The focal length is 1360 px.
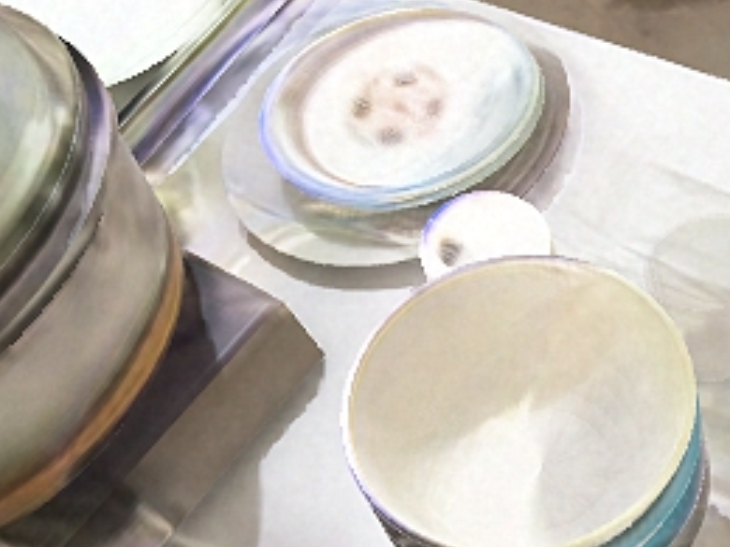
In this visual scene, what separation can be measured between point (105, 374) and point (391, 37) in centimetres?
33.9

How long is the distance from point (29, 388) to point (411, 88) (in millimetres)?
354

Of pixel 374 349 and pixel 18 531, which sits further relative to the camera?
pixel 18 531

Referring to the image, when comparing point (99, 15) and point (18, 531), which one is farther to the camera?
point (99, 15)

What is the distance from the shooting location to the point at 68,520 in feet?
2.415

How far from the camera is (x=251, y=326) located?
30.83 inches

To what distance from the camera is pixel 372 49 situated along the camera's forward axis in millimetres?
930

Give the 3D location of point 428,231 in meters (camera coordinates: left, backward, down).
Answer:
(-0.034, -0.718, -0.022)

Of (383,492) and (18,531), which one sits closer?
(383,492)

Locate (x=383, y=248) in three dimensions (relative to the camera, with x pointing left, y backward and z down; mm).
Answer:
(-12, -840, -16)

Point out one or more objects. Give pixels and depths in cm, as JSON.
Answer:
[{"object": "round white dish", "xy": [445, 99], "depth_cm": 89.6}, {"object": "steel pot", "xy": [105, 293], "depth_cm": 70.0}]

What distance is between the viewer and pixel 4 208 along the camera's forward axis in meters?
0.646

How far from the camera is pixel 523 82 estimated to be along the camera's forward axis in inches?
33.78

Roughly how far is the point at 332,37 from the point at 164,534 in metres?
0.359

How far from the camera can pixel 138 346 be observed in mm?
732

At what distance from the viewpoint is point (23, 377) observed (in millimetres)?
670

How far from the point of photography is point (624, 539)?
0.568 meters

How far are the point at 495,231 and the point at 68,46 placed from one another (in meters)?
0.256
